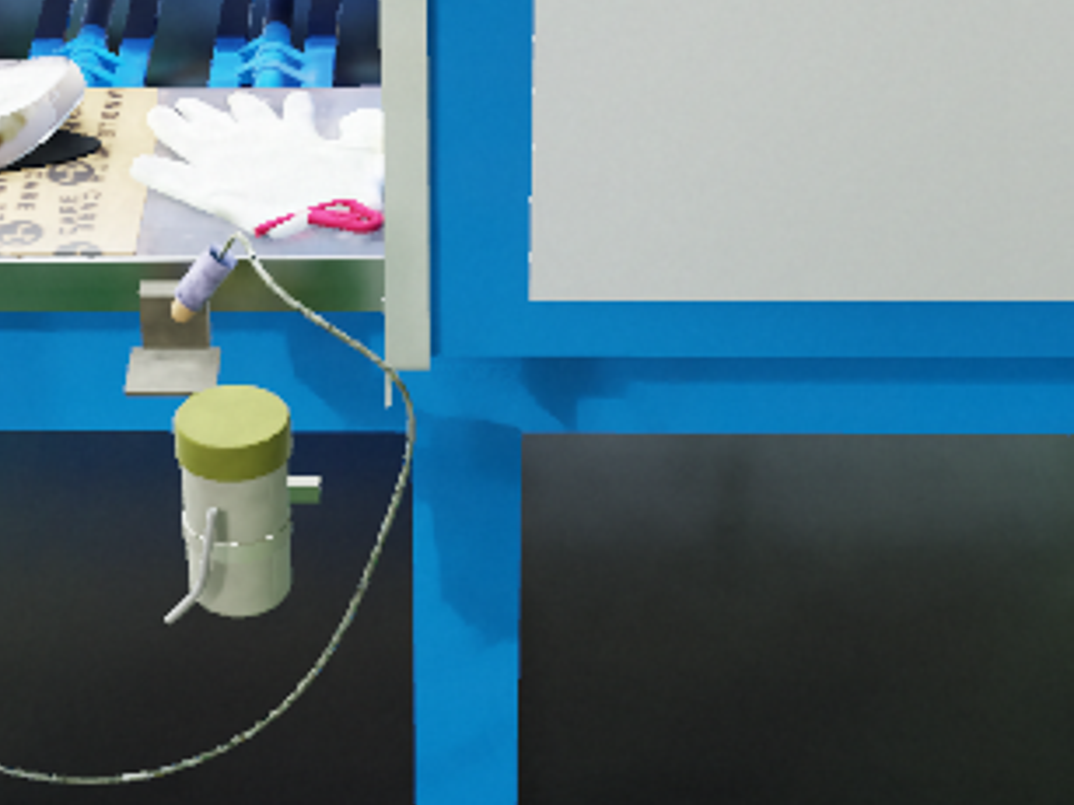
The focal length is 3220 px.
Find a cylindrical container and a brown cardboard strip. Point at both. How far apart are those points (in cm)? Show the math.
Cylindrical container: at (218, 446), depth ≈ 205.4 cm
Brown cardboard strip: at (78, 201), depth ≈ 220.1 cm
Offset across the image ≈ 20.1 cm
Depth offset = 220.1 − 205.4 = 14.7 cm
Total distance = √(offset across the image² + depth offset²) = √(20.1² + 14.7²) = 24.9 cm
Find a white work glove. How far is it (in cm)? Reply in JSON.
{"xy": [260, 176], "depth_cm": 219.9}
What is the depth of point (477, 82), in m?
1.989
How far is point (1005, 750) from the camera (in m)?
2.954
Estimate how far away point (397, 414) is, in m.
2.347
